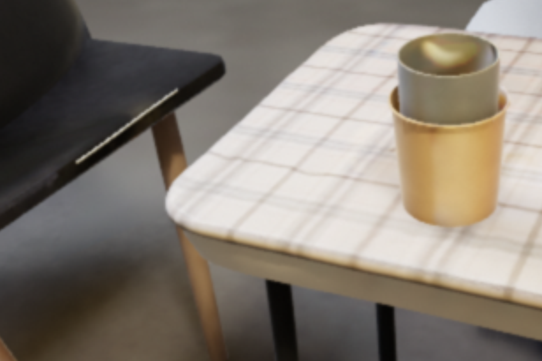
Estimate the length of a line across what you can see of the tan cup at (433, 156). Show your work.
True size ≈ 7.7 cm
Endpoints: (395, 157), (502, 155)
Size in the image = √((502 - 395)² + (157 - 155)²) = 107 px
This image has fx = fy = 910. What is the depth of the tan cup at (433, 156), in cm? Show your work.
Distance from the camera = focal length · true size / size in the image = 910 · 7.7 / 107 = 65.5 cm
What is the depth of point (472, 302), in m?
0.63
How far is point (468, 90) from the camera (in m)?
0.62
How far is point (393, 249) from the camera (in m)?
0.65
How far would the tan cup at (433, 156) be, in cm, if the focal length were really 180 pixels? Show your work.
Distance from the camera = focal length · true size / size in the image = 180 · 7.7 / 107 = 13.0 cm
